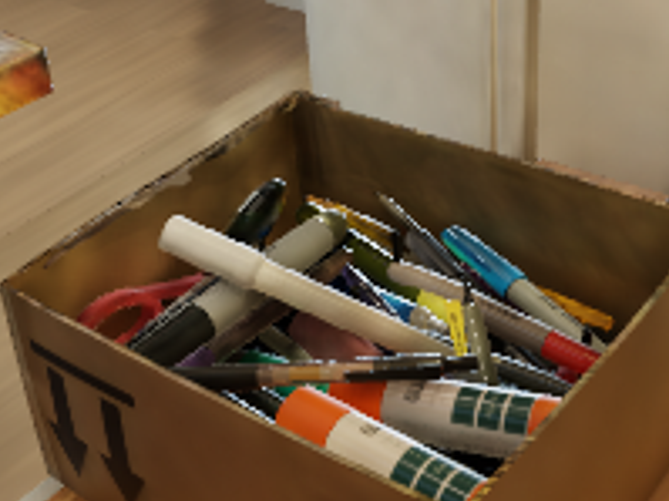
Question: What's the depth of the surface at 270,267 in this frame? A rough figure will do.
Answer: roughly 0.55 meters

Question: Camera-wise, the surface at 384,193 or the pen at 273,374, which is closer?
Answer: the pen at 273,374

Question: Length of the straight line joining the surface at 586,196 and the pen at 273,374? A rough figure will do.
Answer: roughly 0.16 meters

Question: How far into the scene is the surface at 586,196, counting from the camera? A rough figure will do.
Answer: roughly 0.56 meters

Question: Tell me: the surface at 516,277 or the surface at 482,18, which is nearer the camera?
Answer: the surface at 516,277

